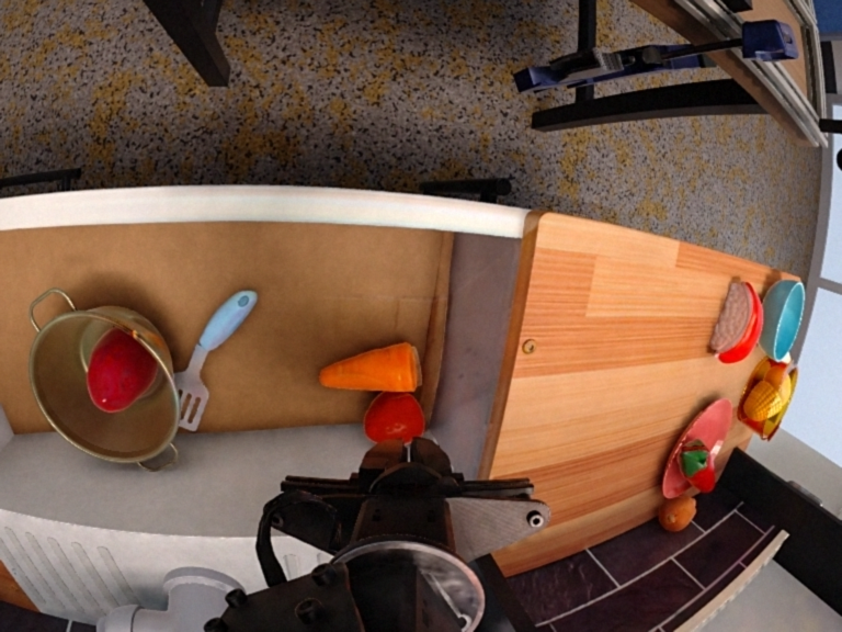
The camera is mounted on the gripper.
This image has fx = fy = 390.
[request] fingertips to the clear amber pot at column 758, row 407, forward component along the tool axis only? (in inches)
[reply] 3.1 inches
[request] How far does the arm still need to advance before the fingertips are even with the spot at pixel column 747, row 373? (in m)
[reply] 0.093 metres
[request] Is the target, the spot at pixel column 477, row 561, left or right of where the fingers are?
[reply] right
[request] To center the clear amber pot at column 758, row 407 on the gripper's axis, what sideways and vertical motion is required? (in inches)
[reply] right: 12.5 inches and down: 0.5 inches
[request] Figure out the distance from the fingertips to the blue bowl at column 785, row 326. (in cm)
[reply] 36.6 centimetres
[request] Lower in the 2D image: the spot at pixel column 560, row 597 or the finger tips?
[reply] the spot at pixel column 560, row 597
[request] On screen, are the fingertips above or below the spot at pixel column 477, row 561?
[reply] above
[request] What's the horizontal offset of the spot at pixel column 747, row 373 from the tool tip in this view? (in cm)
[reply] right: 31.0 centimetres
